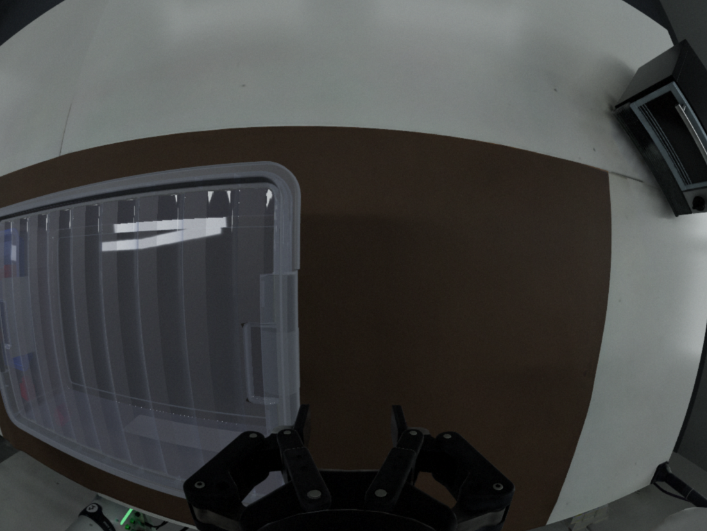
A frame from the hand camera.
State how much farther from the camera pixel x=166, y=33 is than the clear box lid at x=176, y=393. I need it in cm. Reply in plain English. Approximately 16.2 cm.
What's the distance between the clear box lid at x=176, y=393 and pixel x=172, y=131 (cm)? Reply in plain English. Close to 42.9 cm.
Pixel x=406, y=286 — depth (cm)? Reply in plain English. That's 47.5 cm.
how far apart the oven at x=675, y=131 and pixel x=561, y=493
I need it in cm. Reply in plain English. I get 78.5 cm.
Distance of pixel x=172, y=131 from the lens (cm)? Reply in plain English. I'd estimate 47.0 cm.
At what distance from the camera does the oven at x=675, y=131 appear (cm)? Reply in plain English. 34.7 cm.
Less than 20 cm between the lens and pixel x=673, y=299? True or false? False.
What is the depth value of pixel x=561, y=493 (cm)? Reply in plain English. About 48.7 cm from the camera.
